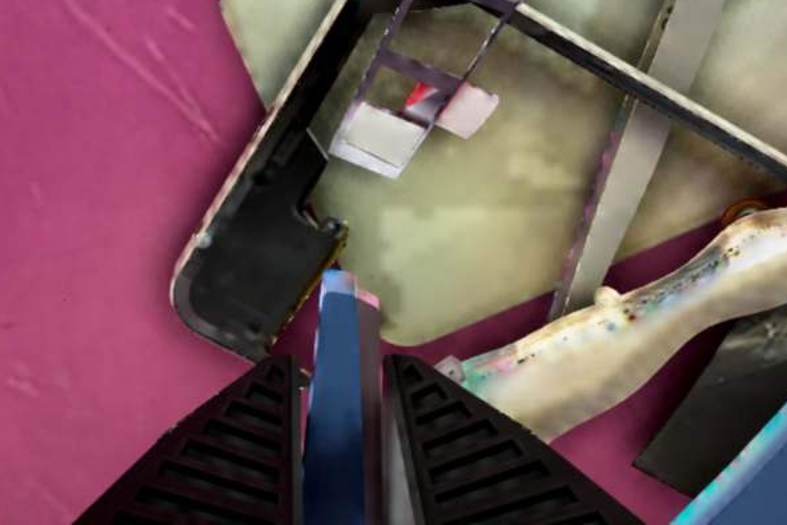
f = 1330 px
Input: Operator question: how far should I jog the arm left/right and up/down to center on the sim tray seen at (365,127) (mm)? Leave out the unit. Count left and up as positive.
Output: -7, 25
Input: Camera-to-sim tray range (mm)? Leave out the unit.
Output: 218
